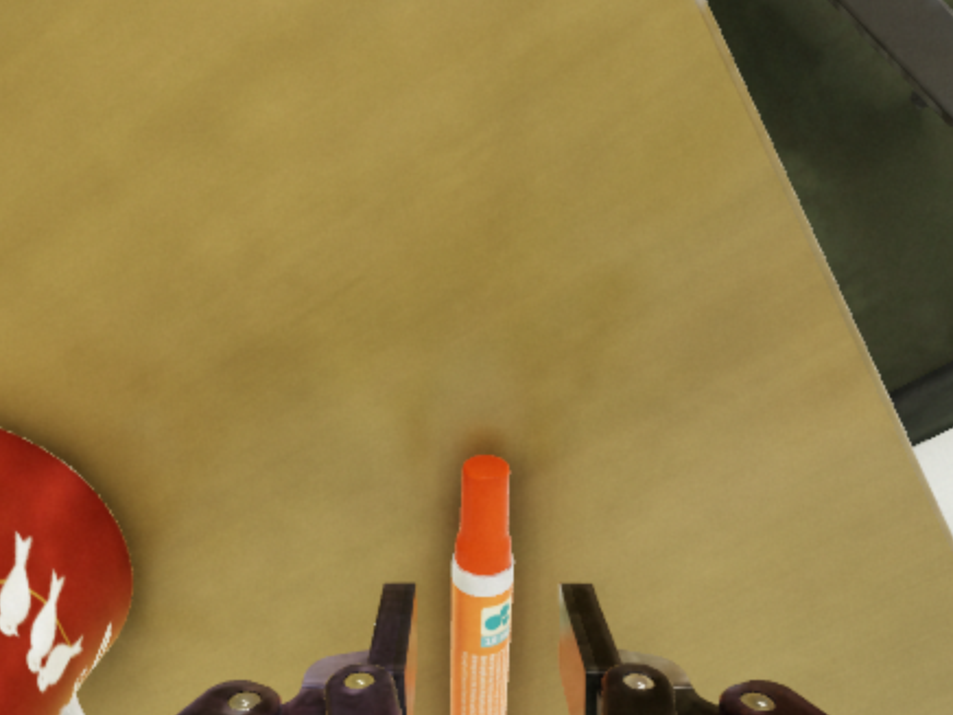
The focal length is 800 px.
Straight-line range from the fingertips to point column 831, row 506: one hundred three millimetres.
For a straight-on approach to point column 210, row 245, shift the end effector sixty-five millimetres left and eighty-four millimetres up.
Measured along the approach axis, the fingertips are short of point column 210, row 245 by twenty millimetres.
